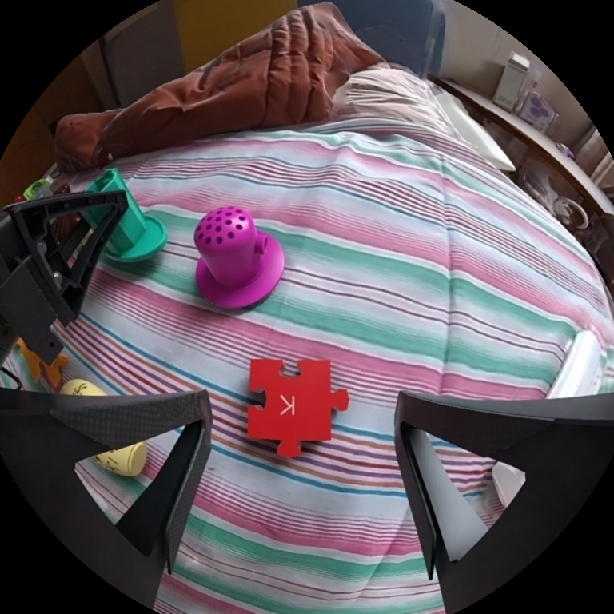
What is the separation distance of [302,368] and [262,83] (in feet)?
0.959

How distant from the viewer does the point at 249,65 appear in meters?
0.173

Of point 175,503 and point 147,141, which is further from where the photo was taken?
point 147,141

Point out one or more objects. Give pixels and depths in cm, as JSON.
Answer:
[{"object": "rust brown cloth", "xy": [88, 162], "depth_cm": 18.9}, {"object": "rust brown quilt", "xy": [273, 91], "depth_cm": 18.1}, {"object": "red puzzle block", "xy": [303, 406], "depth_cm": 9.3}, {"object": "magenta toy", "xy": [241, 271], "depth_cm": 11.8}, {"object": "white pillow", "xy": [364, 86], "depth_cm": 23.6}, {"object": "white rounded case", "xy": [561, 380], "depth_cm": 8.8}]

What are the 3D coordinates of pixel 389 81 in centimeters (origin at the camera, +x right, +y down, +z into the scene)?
(13.3, -36.3, 23.5)

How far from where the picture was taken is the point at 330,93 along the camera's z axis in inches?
8.93

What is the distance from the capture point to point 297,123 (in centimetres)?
21.8

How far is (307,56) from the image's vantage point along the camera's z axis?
17.5 cm

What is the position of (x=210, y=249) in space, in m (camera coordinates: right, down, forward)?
(-0.044, -0.026, 0.100)

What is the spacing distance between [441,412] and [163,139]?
1.102ft

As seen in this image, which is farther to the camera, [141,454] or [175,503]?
[141,454]

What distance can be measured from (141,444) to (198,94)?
1.132ft

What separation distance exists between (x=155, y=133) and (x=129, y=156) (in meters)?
0.071

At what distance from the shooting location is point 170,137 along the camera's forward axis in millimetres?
192

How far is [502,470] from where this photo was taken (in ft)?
0.246

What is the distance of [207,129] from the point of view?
0.199 metres

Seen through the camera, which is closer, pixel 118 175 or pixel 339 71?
pixel 118 175

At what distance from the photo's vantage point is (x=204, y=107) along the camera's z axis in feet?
0.567
